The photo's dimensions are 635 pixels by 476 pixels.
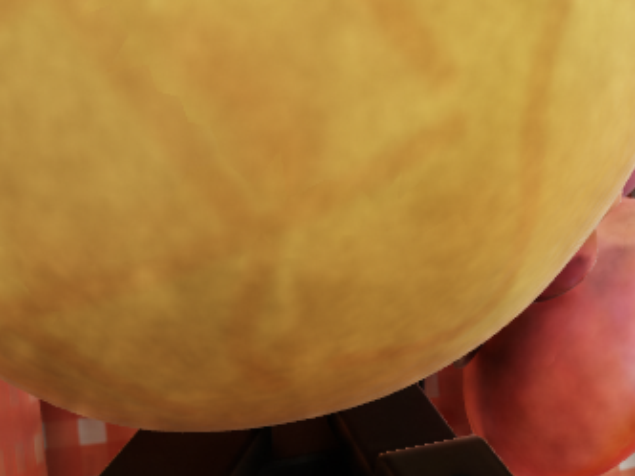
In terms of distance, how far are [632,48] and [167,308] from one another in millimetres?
43

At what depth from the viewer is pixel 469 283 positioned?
0.281ft

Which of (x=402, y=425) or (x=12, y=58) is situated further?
(x=402, y=425)

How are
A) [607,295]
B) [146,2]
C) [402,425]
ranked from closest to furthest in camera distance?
[146,2]
[402,425]
[607,295]

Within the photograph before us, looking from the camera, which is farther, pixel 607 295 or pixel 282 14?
pixel 607 295

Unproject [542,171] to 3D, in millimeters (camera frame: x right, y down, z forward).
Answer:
(18, -5, 81)

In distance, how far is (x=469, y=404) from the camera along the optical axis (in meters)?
0.17

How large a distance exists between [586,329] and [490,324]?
5.7 cm

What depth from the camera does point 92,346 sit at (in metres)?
0.08

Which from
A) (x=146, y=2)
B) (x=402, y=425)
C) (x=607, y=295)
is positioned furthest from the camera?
(x=607, y=295)

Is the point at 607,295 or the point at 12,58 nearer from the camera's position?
the point at 12,58

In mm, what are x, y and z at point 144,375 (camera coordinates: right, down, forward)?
(-14, 12, 84)

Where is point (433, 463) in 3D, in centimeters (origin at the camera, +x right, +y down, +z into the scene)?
(1.2, 2.3, 10.2)

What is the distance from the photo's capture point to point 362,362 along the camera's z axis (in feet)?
0.29

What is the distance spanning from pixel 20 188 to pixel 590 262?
0.10m

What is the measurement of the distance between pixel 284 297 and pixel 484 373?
0.293 feet

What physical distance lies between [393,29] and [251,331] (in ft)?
0.09

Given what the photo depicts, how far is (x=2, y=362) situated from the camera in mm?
87

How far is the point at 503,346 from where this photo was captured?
15.7 centimetres

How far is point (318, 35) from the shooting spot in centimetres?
6.7

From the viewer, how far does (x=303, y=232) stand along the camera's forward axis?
2.92 inches

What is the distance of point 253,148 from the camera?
2.75 inches
